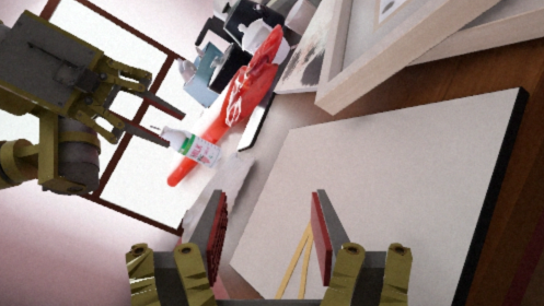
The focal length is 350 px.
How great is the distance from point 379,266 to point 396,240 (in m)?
0.093

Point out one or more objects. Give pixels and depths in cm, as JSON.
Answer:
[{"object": "small white milk bottle", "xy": [184, 142], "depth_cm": 74.2}, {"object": "red plastic bag", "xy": [255, 90], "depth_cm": 69.8}]

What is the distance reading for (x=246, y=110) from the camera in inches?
26.66

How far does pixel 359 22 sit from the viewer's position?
35.6 centimetres

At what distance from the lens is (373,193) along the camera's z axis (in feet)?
0.884

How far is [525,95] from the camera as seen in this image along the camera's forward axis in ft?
0.672

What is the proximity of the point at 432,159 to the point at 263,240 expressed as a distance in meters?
0.218

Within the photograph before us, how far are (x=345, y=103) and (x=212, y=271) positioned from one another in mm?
208

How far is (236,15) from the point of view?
101.1 centimetres

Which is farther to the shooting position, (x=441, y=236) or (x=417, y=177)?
(x=417, y=177)

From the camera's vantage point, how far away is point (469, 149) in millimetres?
214

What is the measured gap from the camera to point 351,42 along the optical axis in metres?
0.349

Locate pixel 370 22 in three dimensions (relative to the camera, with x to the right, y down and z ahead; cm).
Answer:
(9.4, -12.5, 33.3)

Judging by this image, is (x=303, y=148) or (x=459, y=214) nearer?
(x=459, y=214)

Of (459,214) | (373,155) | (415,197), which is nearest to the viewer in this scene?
(459,214)

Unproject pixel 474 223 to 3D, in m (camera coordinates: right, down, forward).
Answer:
(0.109, 0.038, 0.189)

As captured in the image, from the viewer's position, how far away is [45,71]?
40.2 centimetres

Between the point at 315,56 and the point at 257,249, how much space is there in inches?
11.75
